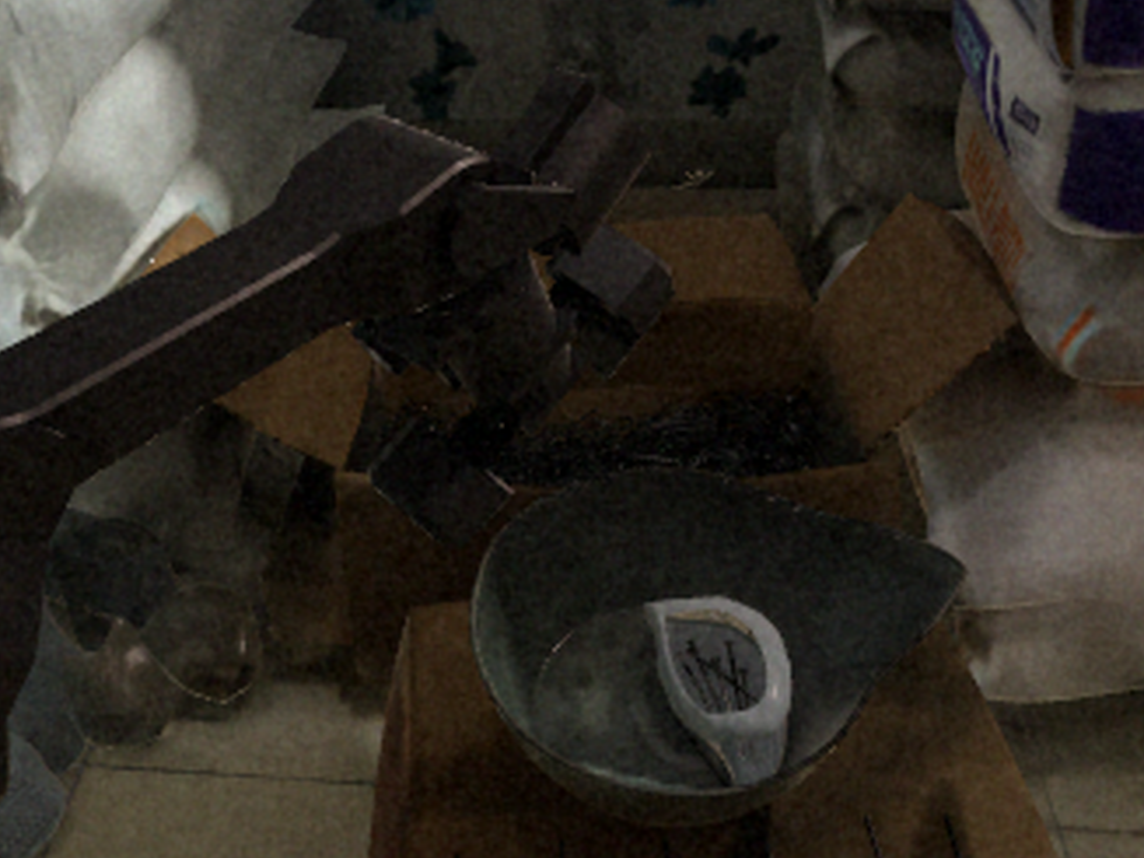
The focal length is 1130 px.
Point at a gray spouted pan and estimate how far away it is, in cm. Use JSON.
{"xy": [582, 586], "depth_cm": 80.3}
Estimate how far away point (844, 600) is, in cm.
74.1
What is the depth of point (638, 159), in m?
0.515
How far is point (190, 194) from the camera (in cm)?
105.6
